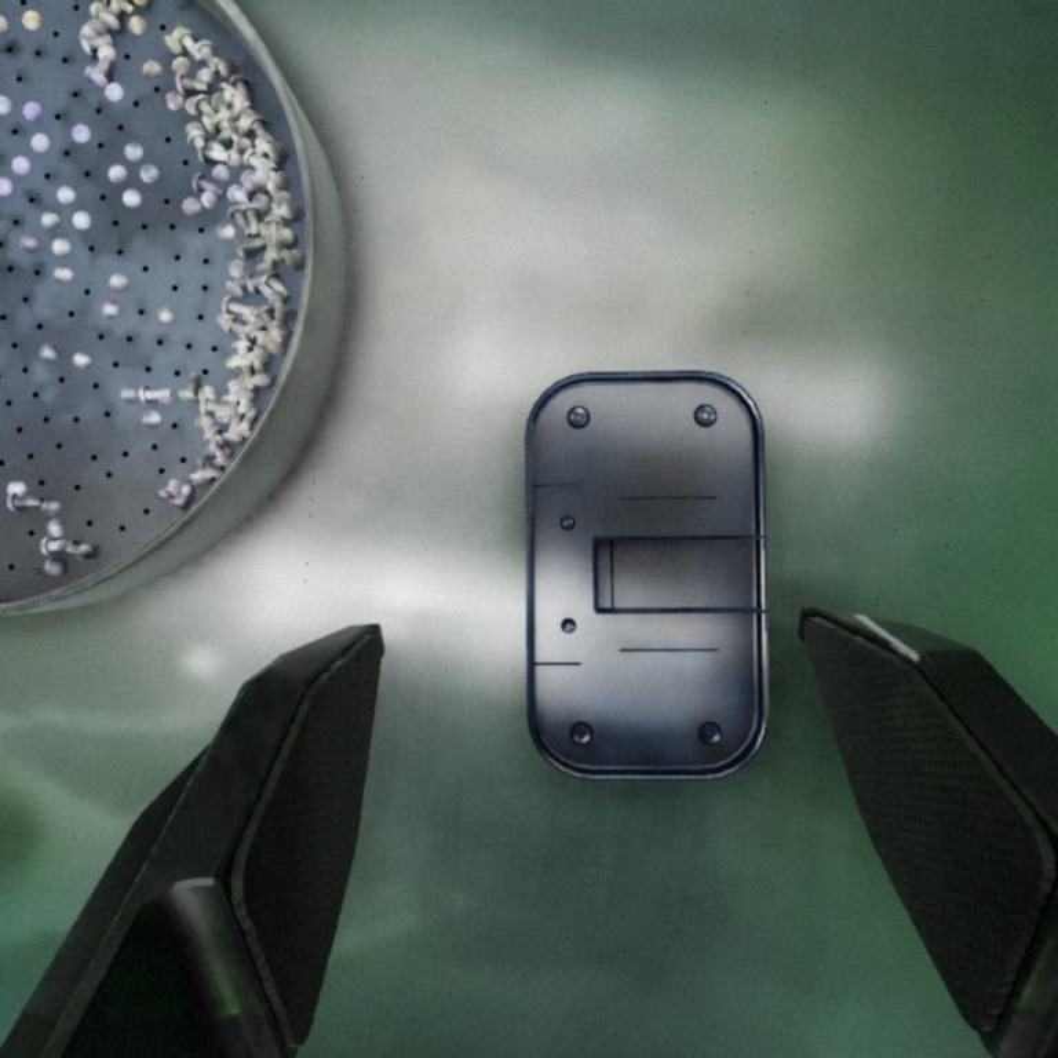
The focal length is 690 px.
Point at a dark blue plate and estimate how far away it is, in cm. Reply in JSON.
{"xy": [612, 688], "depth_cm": 12.0}
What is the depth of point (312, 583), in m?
0.124
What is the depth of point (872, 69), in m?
0.123
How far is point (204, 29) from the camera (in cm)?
11.8
